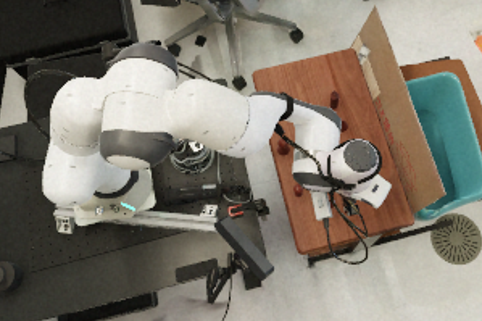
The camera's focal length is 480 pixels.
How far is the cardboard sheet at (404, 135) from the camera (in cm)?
149.2
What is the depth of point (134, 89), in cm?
76.4
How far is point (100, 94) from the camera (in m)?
0.798
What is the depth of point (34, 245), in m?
1.352
